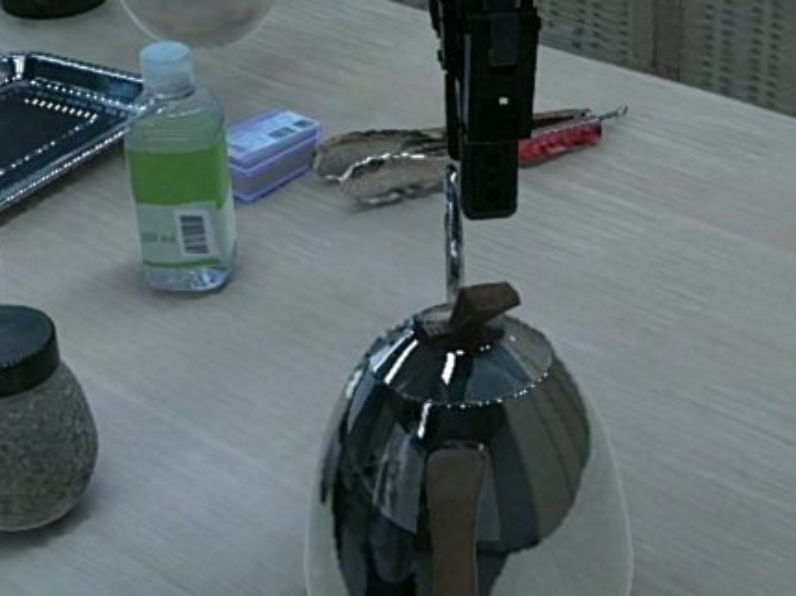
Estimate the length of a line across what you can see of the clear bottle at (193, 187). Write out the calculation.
Physical span: about 6.3 cm
Edges: (131, 194), (231, 184)
Apparent span = sqrt((231 - 131)^2 + (194 - 184)^2) = 100 px
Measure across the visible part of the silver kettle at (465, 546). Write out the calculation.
Physical span: about 14.7 cm
Edges: (303, 555), (631, 538)
Apparent span = sqrt((631 - 303)^2 + (555 - 538)^2) = 328 px
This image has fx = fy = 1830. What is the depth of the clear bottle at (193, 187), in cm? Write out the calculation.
Depth = focal length * physical span / apparent span = 1830 * 6.3 / 100 = 115.3 cm
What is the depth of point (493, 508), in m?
0.763
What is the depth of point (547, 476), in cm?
77.0
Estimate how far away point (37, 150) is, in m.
1.349
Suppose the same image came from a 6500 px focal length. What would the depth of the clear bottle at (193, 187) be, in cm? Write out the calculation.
Depth = focal length * physical span / apparent span = 6500 * 6.3 / 100 = 409.5 cm
